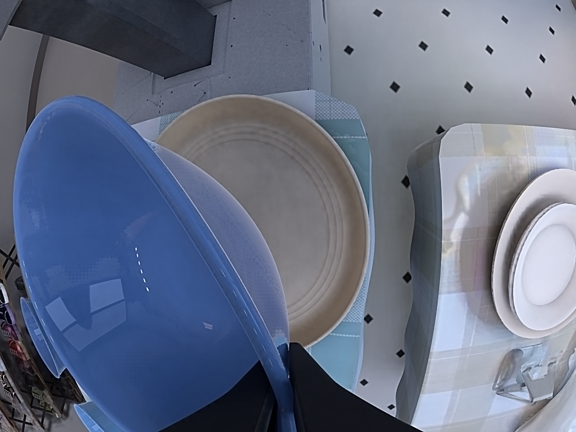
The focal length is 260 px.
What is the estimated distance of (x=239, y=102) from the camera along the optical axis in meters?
0.17

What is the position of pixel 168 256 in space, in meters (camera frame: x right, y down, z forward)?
(-0.076, 0.026, 0.150)

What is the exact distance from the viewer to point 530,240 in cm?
16.9

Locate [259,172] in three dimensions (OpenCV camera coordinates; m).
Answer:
(-0.021, -0.032, 0.186)

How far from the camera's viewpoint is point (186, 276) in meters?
0.15

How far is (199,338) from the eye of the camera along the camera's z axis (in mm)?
148

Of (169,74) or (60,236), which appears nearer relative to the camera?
(60,236)

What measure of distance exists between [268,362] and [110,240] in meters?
0.15

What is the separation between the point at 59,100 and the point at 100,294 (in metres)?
0.14

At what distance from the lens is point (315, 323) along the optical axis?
17.6cm

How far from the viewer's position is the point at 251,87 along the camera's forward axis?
1.250 feet

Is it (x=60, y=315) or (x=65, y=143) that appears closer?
(x=65, y=143)

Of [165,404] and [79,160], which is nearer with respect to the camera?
[79,160]

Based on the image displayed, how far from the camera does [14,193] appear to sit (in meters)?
0.08

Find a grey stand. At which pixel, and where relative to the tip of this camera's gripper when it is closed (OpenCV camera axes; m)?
[526, 372], offset (0.287, 0.142, 0.098)

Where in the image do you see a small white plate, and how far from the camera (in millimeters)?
(510,286), 179 millimeters

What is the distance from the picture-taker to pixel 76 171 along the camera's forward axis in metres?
0.09

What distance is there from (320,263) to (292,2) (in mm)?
435

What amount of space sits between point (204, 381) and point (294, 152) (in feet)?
0.53
